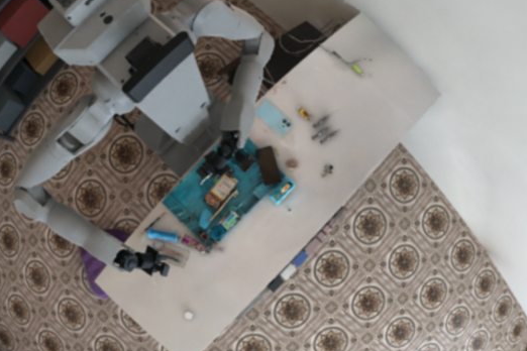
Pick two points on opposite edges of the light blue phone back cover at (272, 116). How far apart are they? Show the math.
Physical size ≈ 16.7 cm
Edges: (260, 105), (288, 131)
Size in the image = √((288 - 260)² + (131 - 105)²) = 38 px
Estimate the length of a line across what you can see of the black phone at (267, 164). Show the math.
Physical size ≈ 16.6 cm
Edges: (262, 147), (273, 184)
Size in the image = √((273 - 262)² + (184 - 147)²) = 39 px
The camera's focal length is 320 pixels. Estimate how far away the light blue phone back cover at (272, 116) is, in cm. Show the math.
Distance from the camera = focal length · physical size / size in the image = 320 · 16.7 / 38 = 140.6 cm
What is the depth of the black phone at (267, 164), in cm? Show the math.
Distance from the camera = focal length · physical size / size in the image = 320 · 16.6 / 39 = 136.2 cm
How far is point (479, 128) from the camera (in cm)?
139.1
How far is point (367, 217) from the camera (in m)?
2.20
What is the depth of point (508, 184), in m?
1.50
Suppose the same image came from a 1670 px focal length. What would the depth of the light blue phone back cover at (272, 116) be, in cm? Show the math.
Distance from the camera = focal length · physical size / size in the image = 1670 · 16.7 / 38 = 733.9 cm
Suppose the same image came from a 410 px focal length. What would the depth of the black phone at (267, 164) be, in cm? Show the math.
Distance from the camera = focal length · physical size / size in the image = 410 · 16.6 / 39 = 174.5 cm
